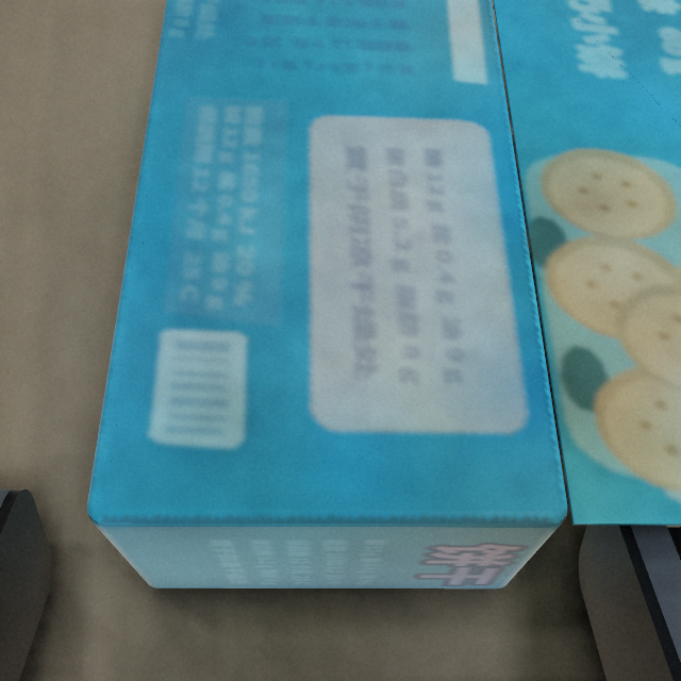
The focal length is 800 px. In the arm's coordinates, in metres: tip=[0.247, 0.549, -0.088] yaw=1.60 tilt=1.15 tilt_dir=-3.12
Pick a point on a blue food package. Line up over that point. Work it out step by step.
Blue food package: at (315, 135)
Spot straight below the gripper: (316, 513)
Error right in the image ≈ 0.000 m
Error up in the image ≈ 0.050 m
Image right, in the arm's axes = (cos(yaw), sin(yaw)) = (cos(1.60), sin(1.60)) = (-0.029, 1.000)
Image up, in the arm's axes = (-sin(yaw), cos(yaw)) = (-1.000, -0.029)
Move = error right · image right + error up · image up = 0.000 · (-0.029, 1.000) + 0.050 · (-1.000, -0.029) = (-0.050, -0.001) m
New position = tip + move = (0.247, 0.549) + (-0.050, -0.001) = (0.197, 0.548) m
Distance to move = √((-0.050)² + (-0.001)²) = 0.050 m
Lined up already (within 0.02 m)? 0.050 ≥ 0.02, so no
